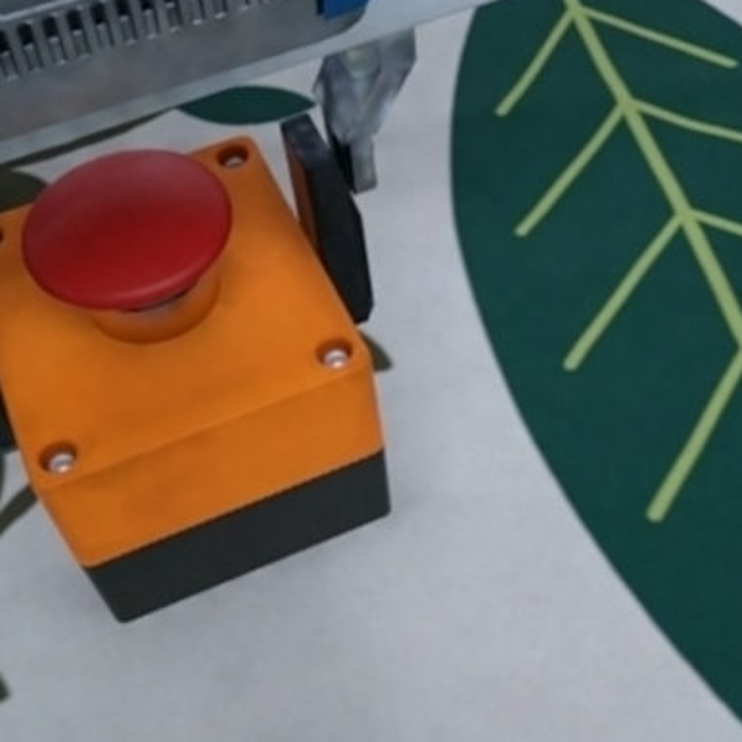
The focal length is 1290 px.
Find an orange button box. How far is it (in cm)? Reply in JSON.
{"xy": [89, 296], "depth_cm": 25.0}
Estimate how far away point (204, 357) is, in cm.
26.8
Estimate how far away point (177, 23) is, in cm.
16.3
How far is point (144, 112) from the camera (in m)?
0.22
